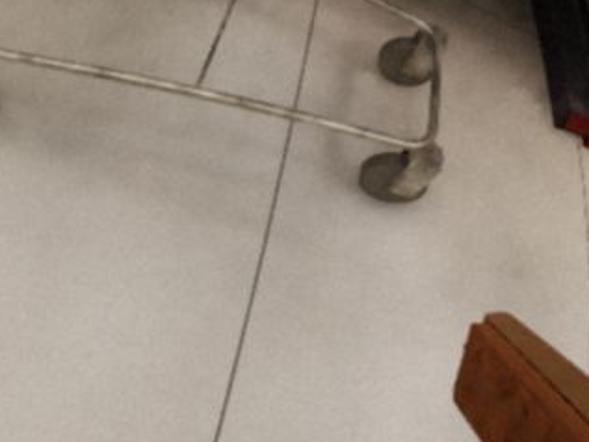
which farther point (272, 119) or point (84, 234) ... point (272, 119)
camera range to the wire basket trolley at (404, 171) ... 70.0 centimetres
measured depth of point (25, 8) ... 73.7 centimetres
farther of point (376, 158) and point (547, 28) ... point (547, 28)
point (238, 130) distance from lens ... 76.2 centimetres
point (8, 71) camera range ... 68.5 centimetres
